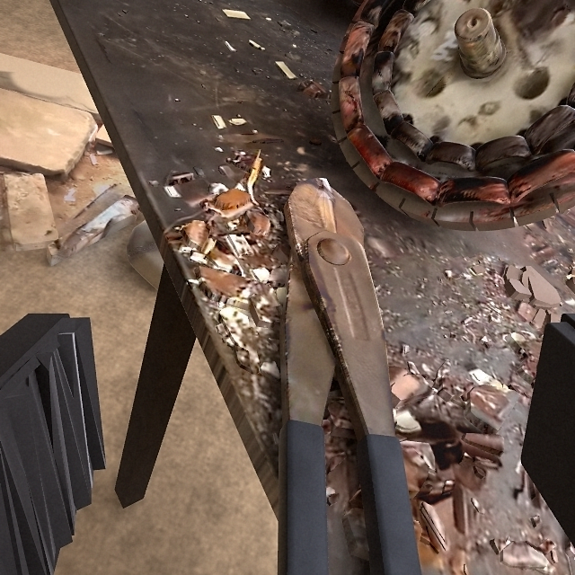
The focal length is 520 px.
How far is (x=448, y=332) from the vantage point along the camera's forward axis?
0.23 m

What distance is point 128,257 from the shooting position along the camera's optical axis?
52.39 inches

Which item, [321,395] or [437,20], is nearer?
[321,395]

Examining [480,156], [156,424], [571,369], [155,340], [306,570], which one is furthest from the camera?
[156,424]

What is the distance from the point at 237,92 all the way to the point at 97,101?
0.08 metres

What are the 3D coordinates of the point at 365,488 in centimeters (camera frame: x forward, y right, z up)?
(15.8, 2.3, -6.1)

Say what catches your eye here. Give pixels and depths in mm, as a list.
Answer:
- pliers [325, 286]: 201 mm

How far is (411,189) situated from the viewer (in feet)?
0.79

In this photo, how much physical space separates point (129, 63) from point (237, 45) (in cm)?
8.9

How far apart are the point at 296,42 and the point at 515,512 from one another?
340mm

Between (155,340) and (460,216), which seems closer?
(460,216)

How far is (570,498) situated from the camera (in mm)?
75

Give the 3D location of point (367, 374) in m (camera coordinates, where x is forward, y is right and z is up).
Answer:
(0.181, 0.028, -0.030)

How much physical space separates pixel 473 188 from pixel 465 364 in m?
0.08

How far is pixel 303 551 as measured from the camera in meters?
0.14

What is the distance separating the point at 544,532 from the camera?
177mm

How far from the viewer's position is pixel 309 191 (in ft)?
0.81

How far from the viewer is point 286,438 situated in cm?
15.6
